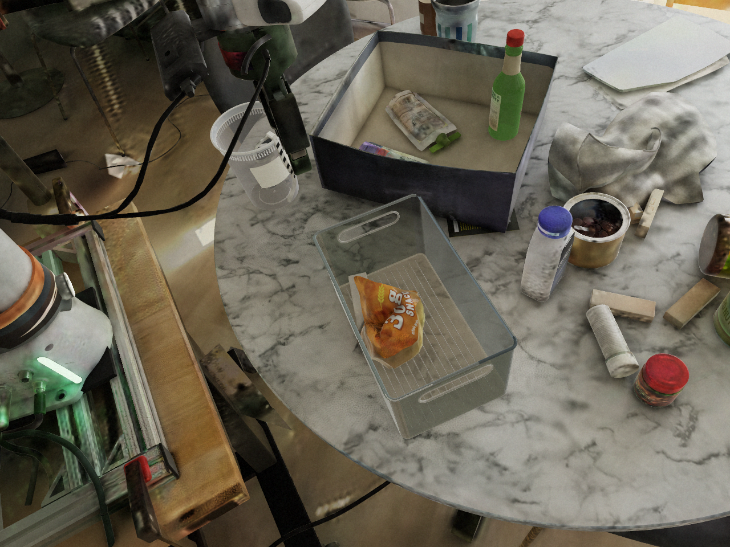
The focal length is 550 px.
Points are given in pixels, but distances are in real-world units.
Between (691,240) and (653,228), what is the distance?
50 millimetres

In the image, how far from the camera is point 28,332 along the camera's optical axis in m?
0.672

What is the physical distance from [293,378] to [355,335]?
0.099 meters

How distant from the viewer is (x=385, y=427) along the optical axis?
0.672m

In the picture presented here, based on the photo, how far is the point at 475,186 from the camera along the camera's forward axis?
75.6 cm

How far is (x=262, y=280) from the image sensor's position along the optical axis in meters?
0.831

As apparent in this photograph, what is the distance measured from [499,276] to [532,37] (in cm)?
57.9

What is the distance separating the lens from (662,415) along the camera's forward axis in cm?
63.3

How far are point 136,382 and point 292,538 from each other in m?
0.639

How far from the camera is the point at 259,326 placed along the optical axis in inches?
30.89

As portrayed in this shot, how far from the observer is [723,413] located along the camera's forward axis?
2.049 feet

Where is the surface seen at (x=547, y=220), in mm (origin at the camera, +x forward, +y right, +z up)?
(646, 214, 62)

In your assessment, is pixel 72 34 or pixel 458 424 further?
pixel 72 34

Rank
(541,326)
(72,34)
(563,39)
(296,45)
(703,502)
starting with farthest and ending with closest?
(72,34), (296,45), (563,39), (541,326), (703,502)

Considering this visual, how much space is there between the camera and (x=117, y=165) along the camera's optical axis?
7.330ft

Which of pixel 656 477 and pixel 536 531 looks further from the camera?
pixel 536 531

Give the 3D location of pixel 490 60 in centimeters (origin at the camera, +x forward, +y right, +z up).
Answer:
(90.5, 20.5, 34.9)
